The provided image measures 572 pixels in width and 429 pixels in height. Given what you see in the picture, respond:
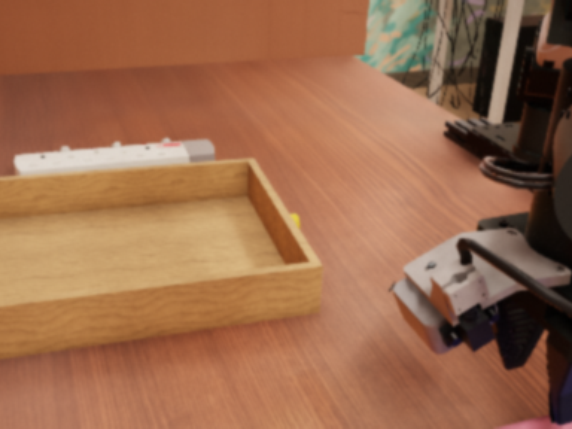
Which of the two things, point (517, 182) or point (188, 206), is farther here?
point (188, 206)

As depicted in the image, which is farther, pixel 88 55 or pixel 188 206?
pixel 88 55

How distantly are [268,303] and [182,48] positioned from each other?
727 millimetres

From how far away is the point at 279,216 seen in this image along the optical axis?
2.038 ft

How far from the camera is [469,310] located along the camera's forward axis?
0.345 m

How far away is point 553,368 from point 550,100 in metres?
0.452

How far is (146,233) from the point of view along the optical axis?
0.659 m

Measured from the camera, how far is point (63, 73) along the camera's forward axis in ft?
3.635

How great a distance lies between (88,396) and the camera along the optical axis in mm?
469

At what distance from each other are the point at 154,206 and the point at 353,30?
2.254 ft

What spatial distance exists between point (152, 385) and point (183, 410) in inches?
1.32

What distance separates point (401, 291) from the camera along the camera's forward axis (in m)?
0.386

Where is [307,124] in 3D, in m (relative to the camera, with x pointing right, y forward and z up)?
(0.029, 0.949, 0.120)

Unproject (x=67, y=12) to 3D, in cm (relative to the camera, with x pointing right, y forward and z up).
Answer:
(-32.7, 108.2, 30.3)

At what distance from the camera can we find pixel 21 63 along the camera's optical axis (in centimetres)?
109.1

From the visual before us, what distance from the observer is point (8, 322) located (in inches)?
19.23

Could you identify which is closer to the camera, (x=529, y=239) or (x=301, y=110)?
(x=529, y=239)
